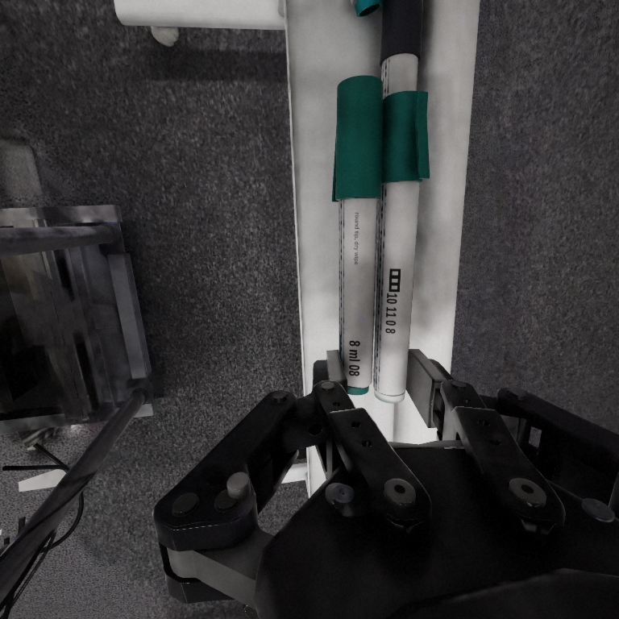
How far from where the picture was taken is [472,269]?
41.55 inches

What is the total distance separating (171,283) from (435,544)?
0.98 m

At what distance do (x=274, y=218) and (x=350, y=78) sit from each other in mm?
832

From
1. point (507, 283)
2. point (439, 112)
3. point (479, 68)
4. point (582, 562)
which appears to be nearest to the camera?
point (582, 562)

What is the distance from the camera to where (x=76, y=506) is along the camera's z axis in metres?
1.07

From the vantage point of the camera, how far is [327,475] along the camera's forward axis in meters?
0.10

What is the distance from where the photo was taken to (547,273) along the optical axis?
109.9 centimetres

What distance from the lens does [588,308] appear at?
1160 millimetres

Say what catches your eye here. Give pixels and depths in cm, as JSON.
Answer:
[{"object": "green capped marker", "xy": [401, 235], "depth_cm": 13.7}]

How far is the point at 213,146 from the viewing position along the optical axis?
85.5 centimetres

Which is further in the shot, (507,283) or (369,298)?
(507,283)

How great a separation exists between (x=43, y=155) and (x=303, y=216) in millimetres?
989

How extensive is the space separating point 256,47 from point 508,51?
2.361 feet

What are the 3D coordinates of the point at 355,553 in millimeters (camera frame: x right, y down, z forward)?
(9, 47, 60)

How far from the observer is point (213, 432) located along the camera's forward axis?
1.07m

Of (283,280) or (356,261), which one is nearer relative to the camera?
(356,261)

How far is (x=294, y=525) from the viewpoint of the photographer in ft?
0.22

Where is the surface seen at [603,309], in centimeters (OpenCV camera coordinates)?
(110.3, 0.2, 117.1)
